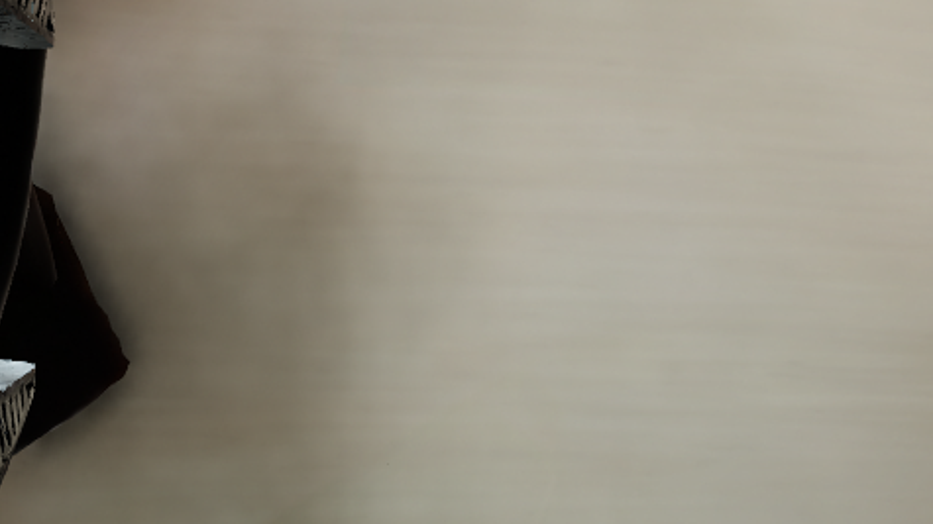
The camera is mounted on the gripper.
How far do I need to slide sideways to line up with pixel column 293, row 0? In centimetres, please. Tell me briefly.

It's 2.2 cm to the right.

30 cm forward along the gripper axis — would that still leave it short of pixel column 71, row 140?

No.

Still short of pixel column 293, row 0 after the jaws advance 8 cm straight ahead?

Yes.

